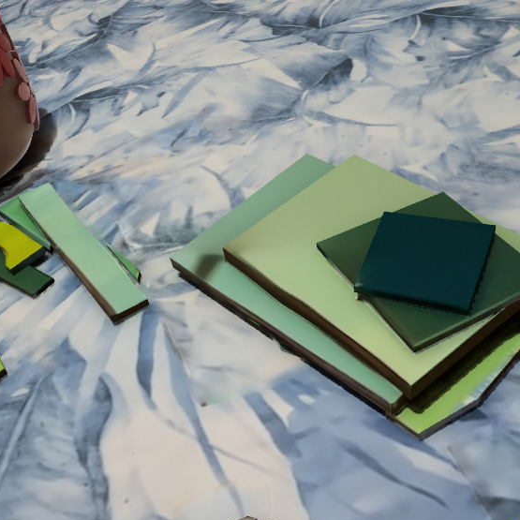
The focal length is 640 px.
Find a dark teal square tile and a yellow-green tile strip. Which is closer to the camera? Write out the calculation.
Dark teal square tile: at (453, 258), depth ≈ 27.6 cm
Yellow-green tile strip: at (19, 247), depth ≈ 38.8 cm
Compare the depths: 27.6 < 38.8
Closer: dark teal square tile
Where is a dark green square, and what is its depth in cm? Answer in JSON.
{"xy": [437, 328], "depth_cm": 25.5}
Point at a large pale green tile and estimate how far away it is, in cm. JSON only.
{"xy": [294, 265], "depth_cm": 30.5}
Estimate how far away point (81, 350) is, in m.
0.33
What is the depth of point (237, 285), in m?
0.32
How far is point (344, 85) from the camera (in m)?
0.47
